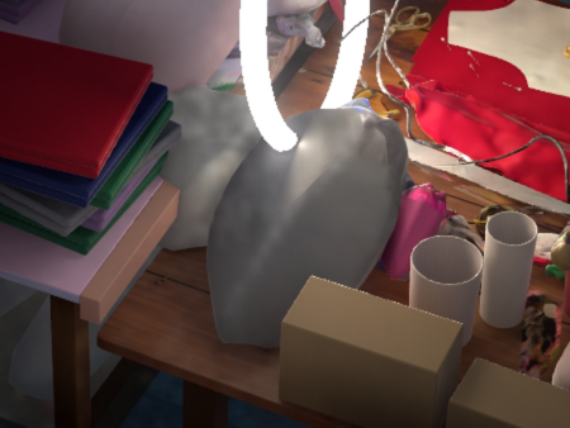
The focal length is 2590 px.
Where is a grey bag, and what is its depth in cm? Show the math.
Pixel: (264, 208)
Edge pixels: (224, 189), (374, 264)
Size in pixels = √((374 − 224)² + (264 − 189)²) = 168 px
Physical size ≈ 27.8 cm
Depth = focal length × physical size / size in pixels = 2590 × 27.8 / 168 = 428.6 cm
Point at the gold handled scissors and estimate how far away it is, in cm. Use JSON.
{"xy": [408, 23], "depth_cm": 485.8}
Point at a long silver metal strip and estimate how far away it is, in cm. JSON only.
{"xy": [430, 156], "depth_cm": 452.1}
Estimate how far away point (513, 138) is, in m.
4.56
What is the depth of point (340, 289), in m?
4.07
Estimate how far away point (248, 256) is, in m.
4.18
